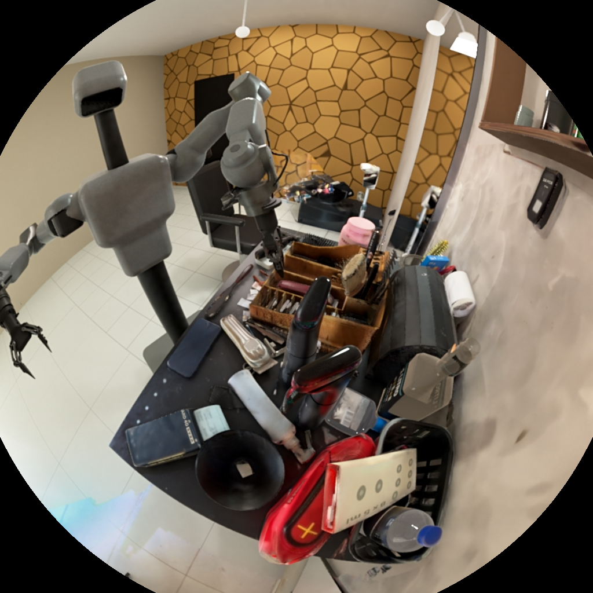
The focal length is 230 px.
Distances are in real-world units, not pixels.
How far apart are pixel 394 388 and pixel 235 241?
60.40 inches

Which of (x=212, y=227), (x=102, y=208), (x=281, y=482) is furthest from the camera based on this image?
(x=212, y=227)

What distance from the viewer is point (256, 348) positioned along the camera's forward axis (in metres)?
0.480

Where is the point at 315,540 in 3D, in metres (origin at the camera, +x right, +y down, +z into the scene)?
(0.027, 0.345, 0.184)

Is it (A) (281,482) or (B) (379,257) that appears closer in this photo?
(A) (281,482)

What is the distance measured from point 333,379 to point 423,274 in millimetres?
411

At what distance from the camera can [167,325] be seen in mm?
933

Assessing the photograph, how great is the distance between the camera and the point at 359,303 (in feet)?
1.757

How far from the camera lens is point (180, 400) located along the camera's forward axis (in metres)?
0.419

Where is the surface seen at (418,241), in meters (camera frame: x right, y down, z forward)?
(0.532, -0.240, 0.864)

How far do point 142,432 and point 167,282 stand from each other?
0.640 metres

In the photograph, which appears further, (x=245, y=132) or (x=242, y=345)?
(x=242, y=345)

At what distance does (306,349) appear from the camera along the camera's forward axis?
324 millimetres

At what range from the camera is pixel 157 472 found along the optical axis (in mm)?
297

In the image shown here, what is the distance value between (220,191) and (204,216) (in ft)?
1.146

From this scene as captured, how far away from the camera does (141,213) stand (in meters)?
0.545

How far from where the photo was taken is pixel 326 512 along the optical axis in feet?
0.599
